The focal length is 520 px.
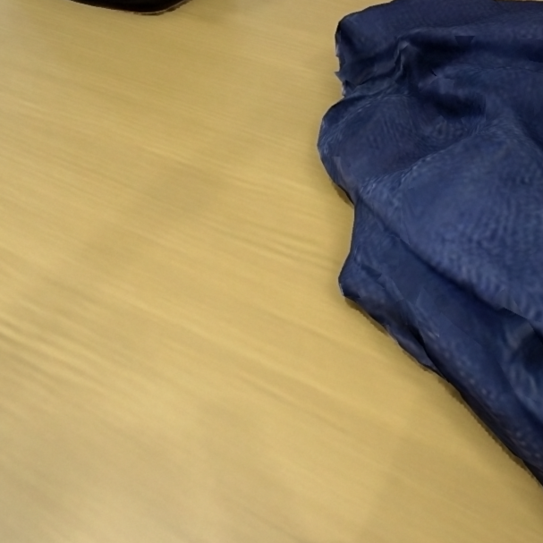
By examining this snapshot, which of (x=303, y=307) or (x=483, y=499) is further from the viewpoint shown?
(x=303, y=307)

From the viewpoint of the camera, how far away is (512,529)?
0.576 ft

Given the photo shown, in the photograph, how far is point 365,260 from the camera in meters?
0.233

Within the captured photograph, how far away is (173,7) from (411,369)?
1.238ft

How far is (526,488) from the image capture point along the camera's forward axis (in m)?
0.184

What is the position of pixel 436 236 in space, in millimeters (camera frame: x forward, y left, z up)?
(208, -66, 14)

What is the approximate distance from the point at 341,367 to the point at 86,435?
109 millimetres

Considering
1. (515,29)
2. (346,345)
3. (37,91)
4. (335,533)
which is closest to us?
(335,533)

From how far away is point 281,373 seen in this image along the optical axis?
22.4cm

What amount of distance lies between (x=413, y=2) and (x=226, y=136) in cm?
13.8

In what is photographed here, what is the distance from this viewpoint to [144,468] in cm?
20.2

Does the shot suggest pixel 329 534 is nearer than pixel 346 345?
Yes

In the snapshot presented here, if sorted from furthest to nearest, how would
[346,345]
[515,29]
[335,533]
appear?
1. [515,29]
2. [346,345]
3. [335,533]

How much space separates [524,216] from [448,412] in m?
0.084

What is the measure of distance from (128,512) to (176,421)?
0.125 ft

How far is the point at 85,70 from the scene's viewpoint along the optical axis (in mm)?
400

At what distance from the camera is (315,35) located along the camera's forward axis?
0.412 meters

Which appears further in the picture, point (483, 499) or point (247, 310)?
point (247, 310)

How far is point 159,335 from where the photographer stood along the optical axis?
24.3cm

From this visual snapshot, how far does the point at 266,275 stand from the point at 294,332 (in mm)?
37

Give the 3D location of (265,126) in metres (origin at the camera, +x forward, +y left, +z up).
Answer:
(0.341, 0.003, 0.091)

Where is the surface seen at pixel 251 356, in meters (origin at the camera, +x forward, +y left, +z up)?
(0.231, 0.008, -0.038)

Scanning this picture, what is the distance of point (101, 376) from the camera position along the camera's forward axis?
231 millimetres
